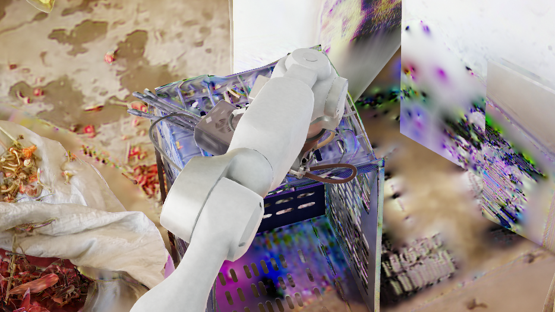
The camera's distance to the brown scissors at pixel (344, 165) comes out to 8.6 ft.
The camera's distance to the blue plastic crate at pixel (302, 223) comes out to 10.2 ft.
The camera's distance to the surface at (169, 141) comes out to 9.0 ft.
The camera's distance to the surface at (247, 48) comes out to 10.5 ft.
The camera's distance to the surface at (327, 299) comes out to 9.8 ft.
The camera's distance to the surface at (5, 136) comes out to 8.9 ft.
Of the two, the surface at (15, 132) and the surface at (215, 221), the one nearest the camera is the surface at (215, 221).
